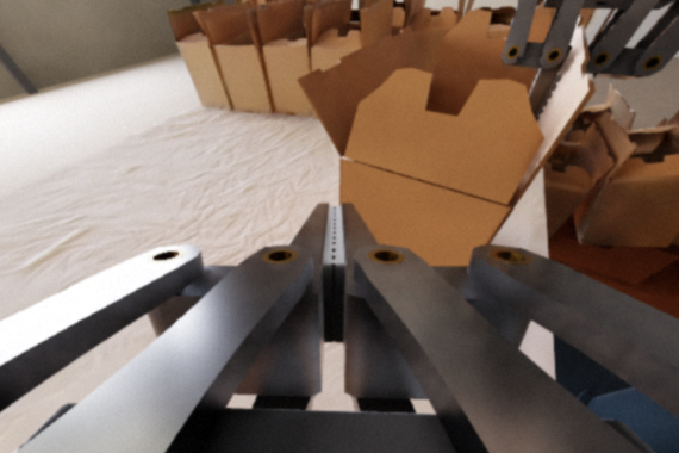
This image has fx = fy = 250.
From what the wrist cam shows, up or down to be dead-on the point at (555, 32)?
up
Which side would I find the point at (555, 32) on relative to my fingers, left or right?
right
By how much should the gripper move forward to bring its tips level with the point at (555, 32)? Answer in cm.
8.0
